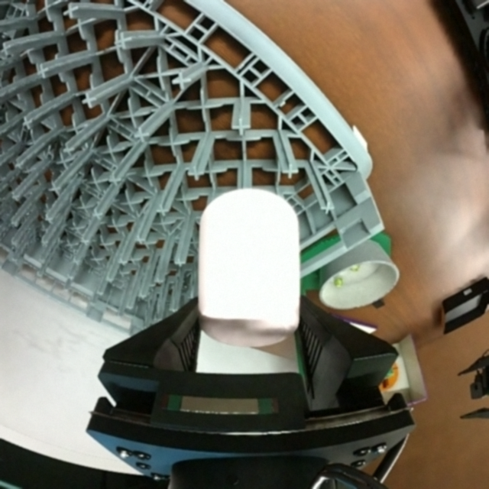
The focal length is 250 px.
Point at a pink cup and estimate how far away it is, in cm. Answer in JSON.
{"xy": [266, 262], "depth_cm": 13.2}
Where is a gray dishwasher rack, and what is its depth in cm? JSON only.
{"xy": [95, 273], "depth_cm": 43.3}
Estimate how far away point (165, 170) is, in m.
0.272
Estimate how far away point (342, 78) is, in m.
0.206
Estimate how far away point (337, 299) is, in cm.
42.4
